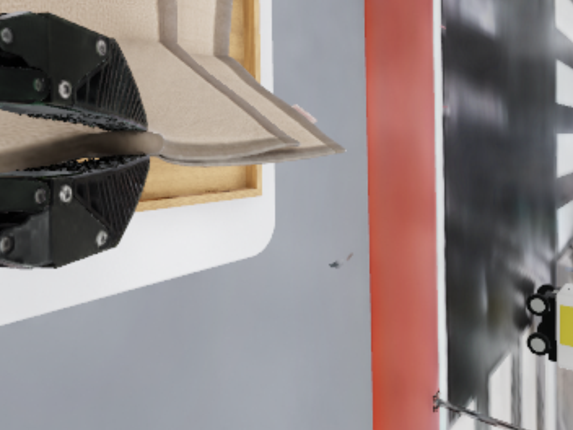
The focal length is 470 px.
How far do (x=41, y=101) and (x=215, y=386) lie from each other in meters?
1.584

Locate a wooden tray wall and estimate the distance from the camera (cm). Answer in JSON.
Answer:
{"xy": [248, 4], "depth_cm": 46.5}

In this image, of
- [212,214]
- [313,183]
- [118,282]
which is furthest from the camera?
[313,183]

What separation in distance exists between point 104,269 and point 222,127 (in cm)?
18.5

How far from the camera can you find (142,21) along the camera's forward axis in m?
0.356

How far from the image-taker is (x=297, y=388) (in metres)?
1.929

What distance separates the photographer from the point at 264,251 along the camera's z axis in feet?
5.635

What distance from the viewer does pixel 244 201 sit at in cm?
51.3

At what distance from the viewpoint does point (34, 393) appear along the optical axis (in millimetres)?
1166

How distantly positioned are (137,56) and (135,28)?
1.67 inches

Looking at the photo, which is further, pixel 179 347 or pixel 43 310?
pixel 179 347

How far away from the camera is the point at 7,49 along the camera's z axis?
0.108 m

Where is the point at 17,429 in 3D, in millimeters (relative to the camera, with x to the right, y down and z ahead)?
(-603, 463, 1146)

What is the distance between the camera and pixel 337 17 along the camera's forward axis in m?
1.946

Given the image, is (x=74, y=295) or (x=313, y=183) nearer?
(x=74, y=295)

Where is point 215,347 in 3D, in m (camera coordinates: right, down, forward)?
(-0.228, 0.406, 1.582)

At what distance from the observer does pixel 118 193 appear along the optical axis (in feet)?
0.545

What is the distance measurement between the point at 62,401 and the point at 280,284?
80.1 cm
